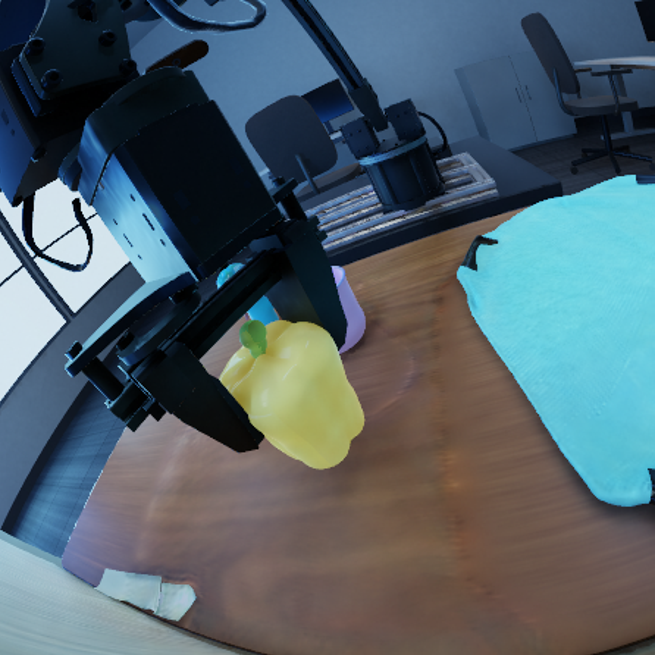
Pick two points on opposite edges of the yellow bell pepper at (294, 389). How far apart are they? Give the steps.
True size ≈ 3.9 cm
Opposite edges: (256, 428), (336, 348)
Apparent size = sqrt((336 - 256)^2 + (428 - 348)^2) = 113 px
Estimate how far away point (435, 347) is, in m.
0.206
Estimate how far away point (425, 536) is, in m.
0.126
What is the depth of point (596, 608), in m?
0.072
